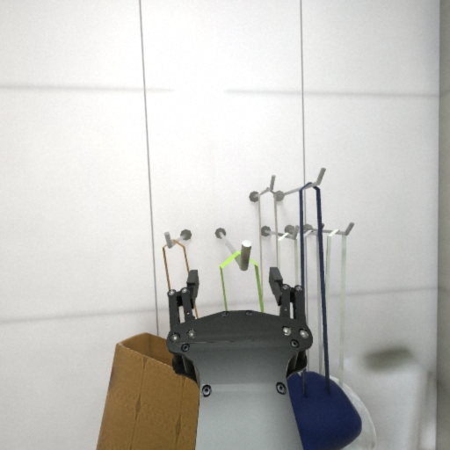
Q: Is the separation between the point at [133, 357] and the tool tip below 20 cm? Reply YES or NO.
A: NO
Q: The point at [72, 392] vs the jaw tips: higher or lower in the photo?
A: lower
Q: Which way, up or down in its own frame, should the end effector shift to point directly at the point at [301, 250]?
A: down
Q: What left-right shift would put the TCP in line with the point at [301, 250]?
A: right: 14.6 cm
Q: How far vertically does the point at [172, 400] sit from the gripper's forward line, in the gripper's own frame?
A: down: 29.4 cm
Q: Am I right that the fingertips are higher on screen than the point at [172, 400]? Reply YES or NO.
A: YES
